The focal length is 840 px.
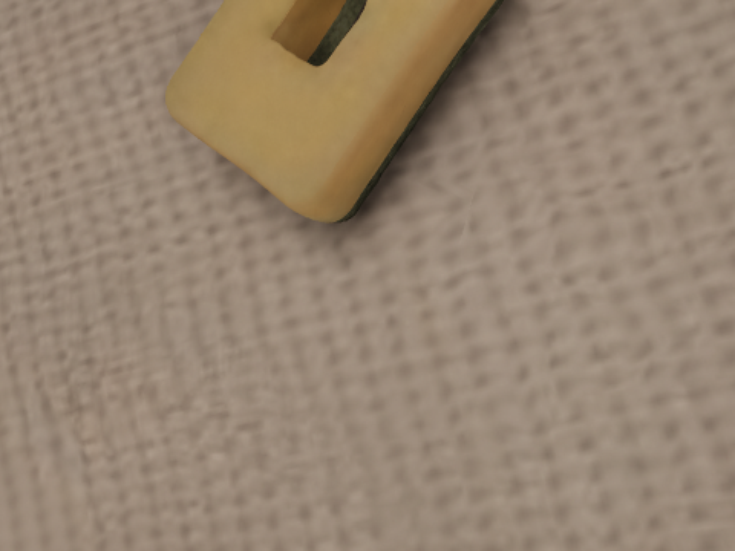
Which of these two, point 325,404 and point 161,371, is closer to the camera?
point 325,404

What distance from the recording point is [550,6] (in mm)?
260

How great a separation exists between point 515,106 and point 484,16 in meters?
0.029

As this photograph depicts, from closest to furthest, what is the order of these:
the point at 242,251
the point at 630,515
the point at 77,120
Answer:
the point at 630,515 < the point at 242,251 < the point at 77,120

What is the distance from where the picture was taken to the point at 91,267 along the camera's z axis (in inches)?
12.20

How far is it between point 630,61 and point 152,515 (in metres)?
0.211

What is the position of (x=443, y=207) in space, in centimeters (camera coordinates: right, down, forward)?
(2.4, -2.1, 26.2)

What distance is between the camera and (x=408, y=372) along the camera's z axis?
257 millimetres

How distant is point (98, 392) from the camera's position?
0.295m

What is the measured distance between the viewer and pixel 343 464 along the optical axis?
0.258 m

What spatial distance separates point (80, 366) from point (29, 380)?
0.076 ft

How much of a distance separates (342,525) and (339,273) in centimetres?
7.8

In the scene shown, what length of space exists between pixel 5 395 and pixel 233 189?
11.5cm

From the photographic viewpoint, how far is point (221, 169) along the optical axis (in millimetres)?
297

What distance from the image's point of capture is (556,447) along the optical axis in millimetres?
236

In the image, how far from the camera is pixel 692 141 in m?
0.236

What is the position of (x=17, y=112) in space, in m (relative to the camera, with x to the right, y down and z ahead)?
(-0.137, -0.064, 0.336)

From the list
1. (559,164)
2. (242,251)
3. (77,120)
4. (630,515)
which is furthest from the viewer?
(77,120)

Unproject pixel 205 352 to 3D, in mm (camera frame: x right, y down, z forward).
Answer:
(-54, 26, 284)

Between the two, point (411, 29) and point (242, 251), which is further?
point (242, 251)

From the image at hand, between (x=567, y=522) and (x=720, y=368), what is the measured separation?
0.060m

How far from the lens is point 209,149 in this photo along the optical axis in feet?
0.986

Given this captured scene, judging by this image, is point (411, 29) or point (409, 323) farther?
point (409, 323)
